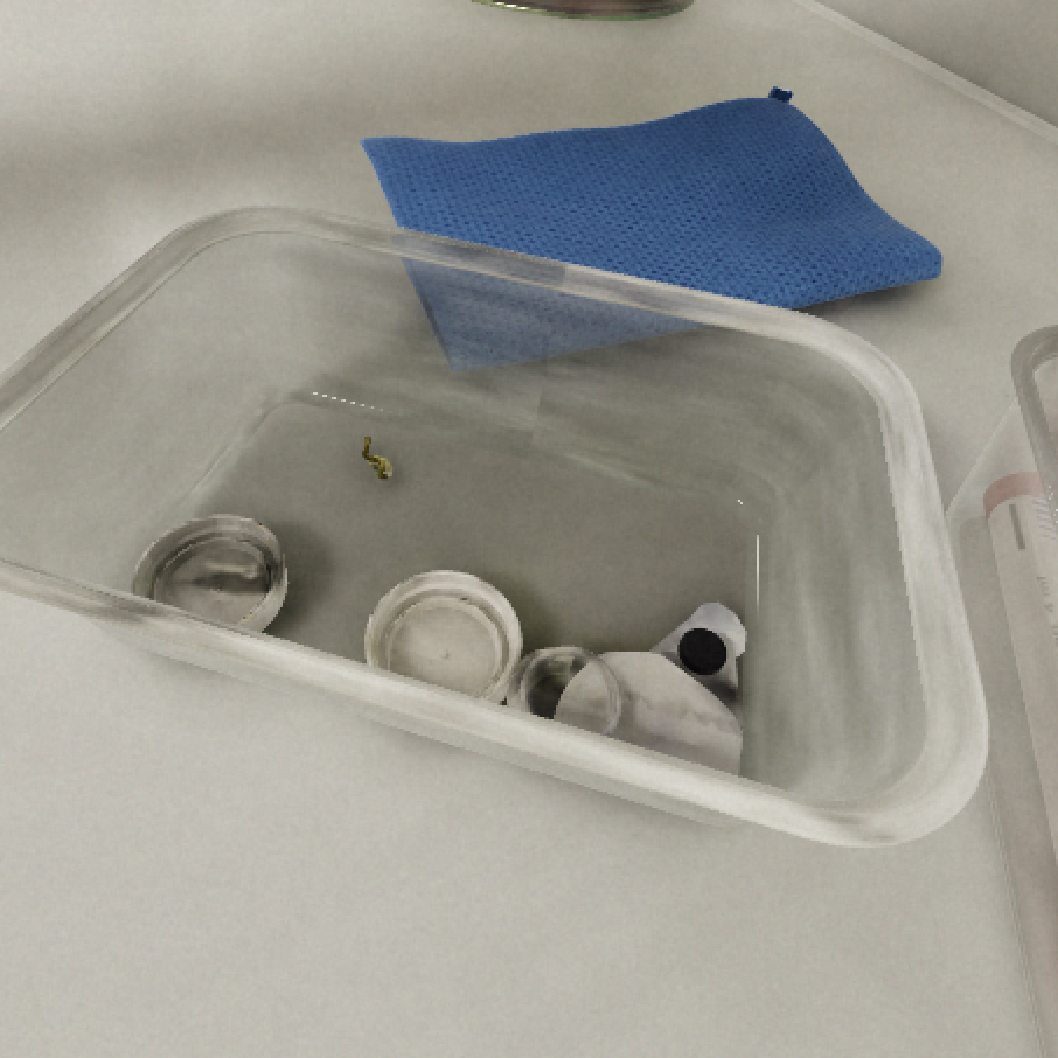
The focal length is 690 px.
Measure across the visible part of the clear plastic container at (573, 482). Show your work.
Actual span ≈ 17.7 cm
Opposite edges: (35, 344), (971, 635)
Span in pixels = √((971 − 35)² + (635 − 344)²) = 980 px
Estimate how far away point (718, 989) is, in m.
0.118
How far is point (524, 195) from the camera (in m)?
0.256
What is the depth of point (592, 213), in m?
0.255
